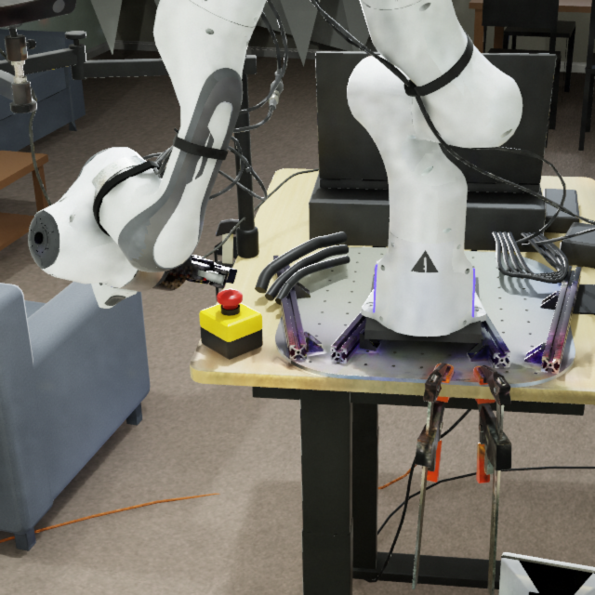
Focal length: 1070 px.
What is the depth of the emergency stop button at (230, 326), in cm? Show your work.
Actual span ~ 9.2 cm
Endpoints: (210, 306), (253, 349)
Span in the image = sqrt((253 - 210)**2 + (349 - 306)**2) = 61 px
Distance from the camera = focal length * actual span / span in the image = 1070 * 9.2 / 61 = 161.4 cm
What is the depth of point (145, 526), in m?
2.972
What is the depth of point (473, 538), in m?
2.889
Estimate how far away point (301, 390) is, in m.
1.611
